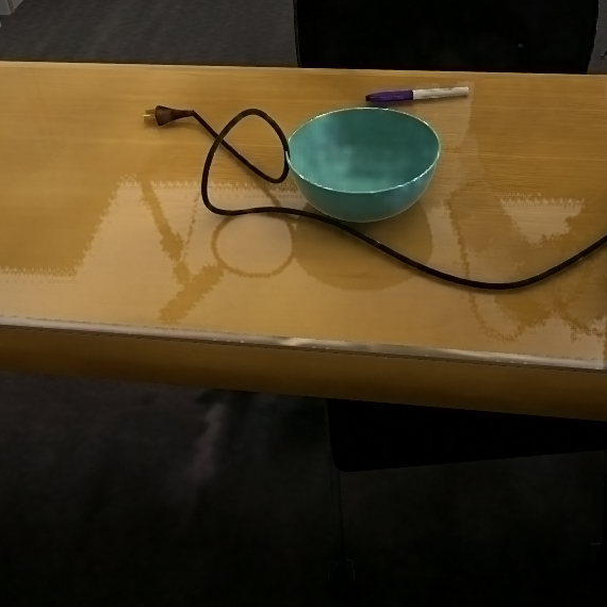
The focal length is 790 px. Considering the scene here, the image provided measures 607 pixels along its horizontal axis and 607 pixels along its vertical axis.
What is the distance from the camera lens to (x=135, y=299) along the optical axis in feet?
2.65

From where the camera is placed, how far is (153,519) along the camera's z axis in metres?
1.53

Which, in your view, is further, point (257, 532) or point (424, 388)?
point (257, 532)

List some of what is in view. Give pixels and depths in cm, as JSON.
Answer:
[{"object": "teal bowl", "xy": [334, 164], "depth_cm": 93.9}]

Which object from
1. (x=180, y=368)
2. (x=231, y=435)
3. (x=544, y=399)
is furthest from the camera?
(x=231, y=435)

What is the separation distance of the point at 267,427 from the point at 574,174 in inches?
37.39

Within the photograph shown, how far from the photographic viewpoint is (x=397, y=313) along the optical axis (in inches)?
30.41

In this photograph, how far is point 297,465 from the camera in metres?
1.60

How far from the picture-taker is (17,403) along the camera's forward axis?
1.77 m

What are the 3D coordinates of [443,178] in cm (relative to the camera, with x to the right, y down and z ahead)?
(16.6, -14.8, 92.9)

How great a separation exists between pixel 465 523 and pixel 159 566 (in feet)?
1.91

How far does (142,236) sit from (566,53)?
0.73 metres

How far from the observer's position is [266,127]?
103.2 centimetres

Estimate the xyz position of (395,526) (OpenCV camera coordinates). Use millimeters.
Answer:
(175, 425, 1493)

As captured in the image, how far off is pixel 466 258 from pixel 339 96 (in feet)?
1.21

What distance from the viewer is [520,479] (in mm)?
1551

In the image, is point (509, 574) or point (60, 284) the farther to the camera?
point (509, 574)

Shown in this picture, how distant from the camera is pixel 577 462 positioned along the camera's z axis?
5.154ft
